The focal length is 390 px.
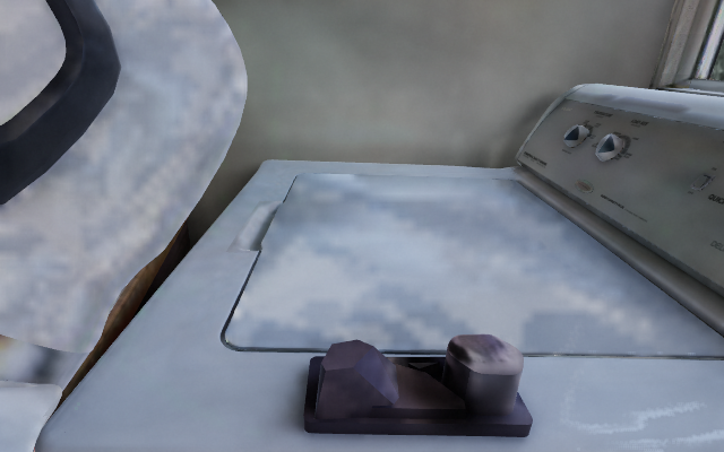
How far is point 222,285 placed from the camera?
39.1cm

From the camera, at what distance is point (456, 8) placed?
794 mm

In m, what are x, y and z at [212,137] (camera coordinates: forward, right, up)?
(0.151, -0.058, 0.034)

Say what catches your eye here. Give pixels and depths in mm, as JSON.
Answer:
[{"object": "knob", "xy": [614, 146], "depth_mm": 579}]

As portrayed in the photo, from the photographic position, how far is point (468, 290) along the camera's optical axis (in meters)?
0.386

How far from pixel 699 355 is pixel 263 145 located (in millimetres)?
821

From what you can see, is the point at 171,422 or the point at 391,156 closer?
the point at 171,422

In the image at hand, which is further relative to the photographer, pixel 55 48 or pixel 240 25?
pixel 240 25

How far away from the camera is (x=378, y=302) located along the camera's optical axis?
365mm

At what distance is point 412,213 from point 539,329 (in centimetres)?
26.2

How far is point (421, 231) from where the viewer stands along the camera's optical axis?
507 mm

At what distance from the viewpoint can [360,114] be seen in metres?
0.875

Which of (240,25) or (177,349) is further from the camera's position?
(240,25)

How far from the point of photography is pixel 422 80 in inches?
33.42

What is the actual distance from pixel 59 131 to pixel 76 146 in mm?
14

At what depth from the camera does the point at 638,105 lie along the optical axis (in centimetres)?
60.7

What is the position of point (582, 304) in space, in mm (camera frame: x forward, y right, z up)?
(376, 211, -75)

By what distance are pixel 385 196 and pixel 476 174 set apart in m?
0.271
